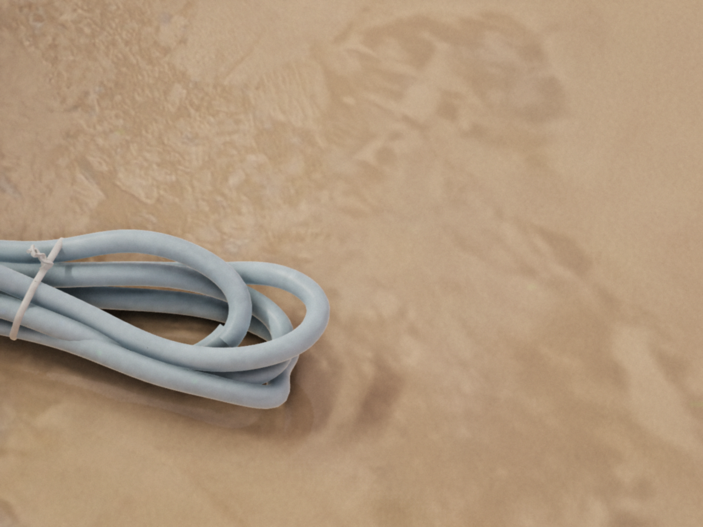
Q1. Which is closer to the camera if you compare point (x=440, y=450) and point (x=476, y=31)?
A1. point (x=440, y=450)

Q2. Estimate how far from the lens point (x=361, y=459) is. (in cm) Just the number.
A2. 79.2

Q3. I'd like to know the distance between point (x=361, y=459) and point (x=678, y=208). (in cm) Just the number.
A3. 15.8

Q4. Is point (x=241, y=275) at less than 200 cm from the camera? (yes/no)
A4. Yes

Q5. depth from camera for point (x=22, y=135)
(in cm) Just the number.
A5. 86.9

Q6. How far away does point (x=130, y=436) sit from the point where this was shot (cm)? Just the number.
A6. 78.9

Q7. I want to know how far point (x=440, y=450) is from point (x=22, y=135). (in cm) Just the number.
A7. 18.3

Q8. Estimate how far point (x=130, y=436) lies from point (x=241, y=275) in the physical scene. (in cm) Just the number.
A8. 6.2

